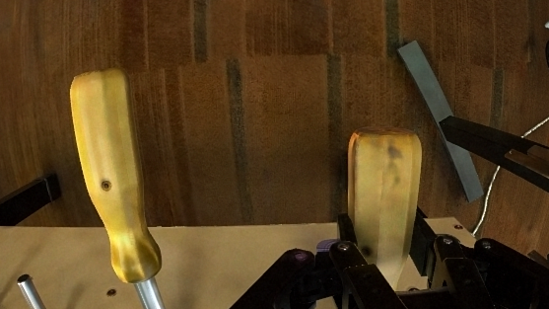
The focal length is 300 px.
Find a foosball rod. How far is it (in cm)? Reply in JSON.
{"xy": [386, 181], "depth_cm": 13.4}
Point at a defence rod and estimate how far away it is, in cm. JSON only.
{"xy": [112, 169], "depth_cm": 13.1}
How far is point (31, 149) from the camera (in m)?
0.90
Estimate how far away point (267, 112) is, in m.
0.92
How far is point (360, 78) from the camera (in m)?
0.89
